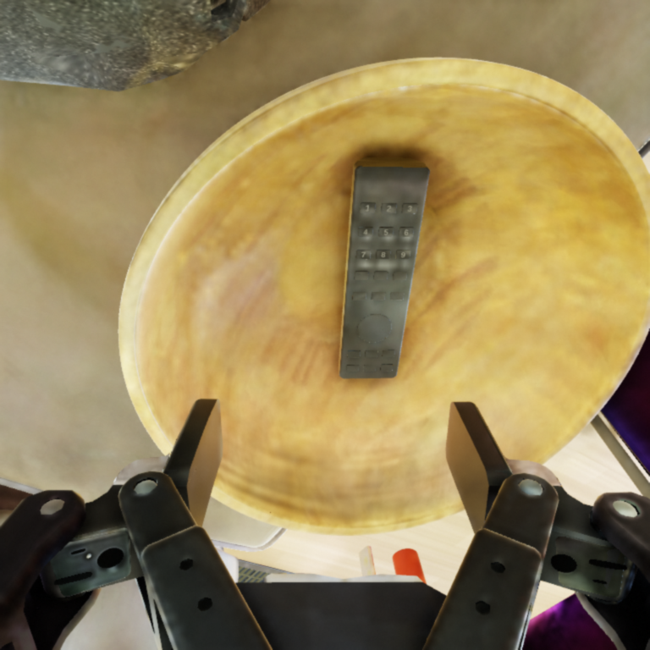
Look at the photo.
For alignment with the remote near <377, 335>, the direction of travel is right.
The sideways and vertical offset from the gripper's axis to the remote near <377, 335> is 0.033 metres right and 0.045 metres down.
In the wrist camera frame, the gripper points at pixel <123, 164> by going up.
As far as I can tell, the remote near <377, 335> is 0.338 metres from the camera.
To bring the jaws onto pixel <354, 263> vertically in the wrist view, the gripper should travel 0.010 metres up.
